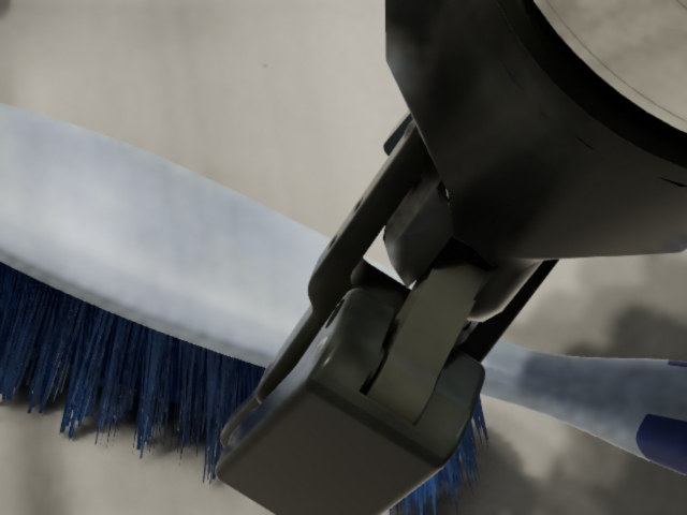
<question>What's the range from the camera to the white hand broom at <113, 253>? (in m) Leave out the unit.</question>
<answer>0.502</answer>
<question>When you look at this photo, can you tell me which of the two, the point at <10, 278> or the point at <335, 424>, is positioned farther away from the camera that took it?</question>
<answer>point at <10, 278></answer>
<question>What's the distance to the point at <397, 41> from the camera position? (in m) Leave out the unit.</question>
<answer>0.362</answer>
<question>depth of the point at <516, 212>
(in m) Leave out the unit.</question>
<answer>0.357</answer>
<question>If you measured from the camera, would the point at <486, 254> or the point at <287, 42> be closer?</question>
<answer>point at <486, 254></answer>
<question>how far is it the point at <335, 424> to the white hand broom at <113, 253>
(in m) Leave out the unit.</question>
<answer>0.146</answer>
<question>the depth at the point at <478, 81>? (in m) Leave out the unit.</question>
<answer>0.342</answer>
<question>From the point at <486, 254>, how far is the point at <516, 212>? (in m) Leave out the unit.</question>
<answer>0.016</answer>
